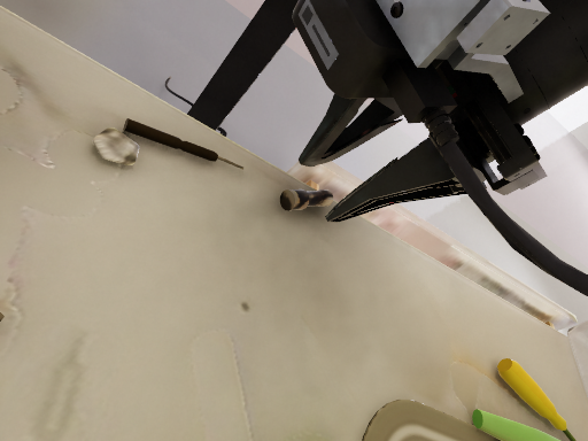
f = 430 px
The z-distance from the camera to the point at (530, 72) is 17.3 centimeters.
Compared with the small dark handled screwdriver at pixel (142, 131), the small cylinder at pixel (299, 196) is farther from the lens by 3.7 centimeters.
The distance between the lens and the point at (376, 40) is 12.9 centimeters.
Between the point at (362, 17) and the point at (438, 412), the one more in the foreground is the point at (362, 17).
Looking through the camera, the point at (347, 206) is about 22.7 centimeters away.
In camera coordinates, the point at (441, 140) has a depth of 13.3 centimeters.
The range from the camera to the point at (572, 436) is 31.0 centimeters.
